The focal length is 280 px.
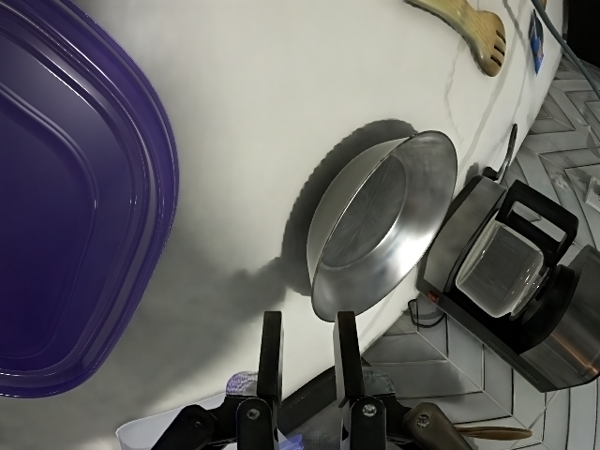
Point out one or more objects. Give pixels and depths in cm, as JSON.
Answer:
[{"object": "glass carafe", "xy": [495, 259], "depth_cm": 23.5}, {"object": "wooden spatula", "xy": [461, 15], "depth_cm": 11.4}, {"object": "blue packet", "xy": [538, 50], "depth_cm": 23.4}, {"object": "brown wooden utensil", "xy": [515, 434], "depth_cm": 19.7}, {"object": "silver dish", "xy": [390, 187], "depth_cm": 17.5}]

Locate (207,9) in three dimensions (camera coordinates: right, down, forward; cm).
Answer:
(-2.8, -6.6, 6.3)

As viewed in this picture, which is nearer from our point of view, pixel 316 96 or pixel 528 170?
pixel 316 96

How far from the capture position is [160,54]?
64 millimetres

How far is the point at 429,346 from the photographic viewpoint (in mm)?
365

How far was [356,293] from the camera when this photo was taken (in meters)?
0.193

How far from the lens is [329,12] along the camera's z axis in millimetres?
86

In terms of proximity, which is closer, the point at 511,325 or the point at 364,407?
the point at 364,407

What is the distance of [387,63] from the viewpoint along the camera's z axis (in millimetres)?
118

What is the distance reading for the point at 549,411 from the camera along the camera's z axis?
0.219 meters

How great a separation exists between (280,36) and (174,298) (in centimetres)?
11.9

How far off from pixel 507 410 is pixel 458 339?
14.5 centimetres

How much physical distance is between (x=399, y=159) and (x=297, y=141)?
0.083 metres

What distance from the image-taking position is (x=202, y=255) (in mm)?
115

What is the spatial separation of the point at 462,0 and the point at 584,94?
2.523 feet

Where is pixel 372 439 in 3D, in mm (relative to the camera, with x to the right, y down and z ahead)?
(23, 67, 66)

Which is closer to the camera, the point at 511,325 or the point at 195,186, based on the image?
the point at 195,186

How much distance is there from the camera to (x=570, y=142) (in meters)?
0.382
